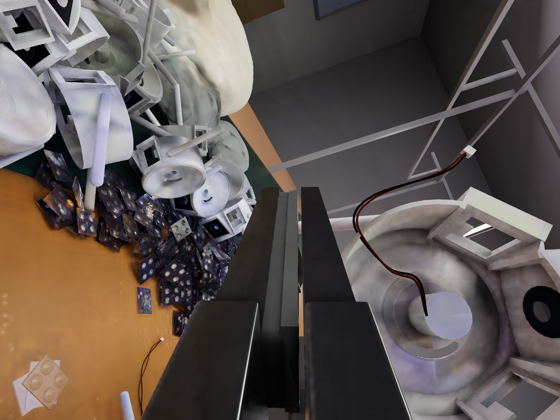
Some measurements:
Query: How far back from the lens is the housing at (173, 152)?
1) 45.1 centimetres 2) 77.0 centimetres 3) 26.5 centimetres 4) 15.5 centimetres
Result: 1) 45.1 centimetres
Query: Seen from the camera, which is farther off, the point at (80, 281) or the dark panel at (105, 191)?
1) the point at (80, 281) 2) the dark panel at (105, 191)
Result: 2) the dark panel at (105, 191)
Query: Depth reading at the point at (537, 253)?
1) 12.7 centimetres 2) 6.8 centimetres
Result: 1) 12.7 centimetres
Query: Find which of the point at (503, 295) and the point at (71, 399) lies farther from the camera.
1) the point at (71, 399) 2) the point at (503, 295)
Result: 1) the point at (71, 399)
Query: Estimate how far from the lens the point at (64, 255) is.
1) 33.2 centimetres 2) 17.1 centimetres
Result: 1) 33.2 centimetres
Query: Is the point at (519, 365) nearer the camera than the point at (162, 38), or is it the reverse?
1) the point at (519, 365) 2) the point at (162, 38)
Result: 1) the point at (519, 365)
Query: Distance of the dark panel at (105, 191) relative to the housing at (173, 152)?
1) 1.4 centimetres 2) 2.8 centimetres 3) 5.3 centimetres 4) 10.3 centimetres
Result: 4) 10.3 centimetres
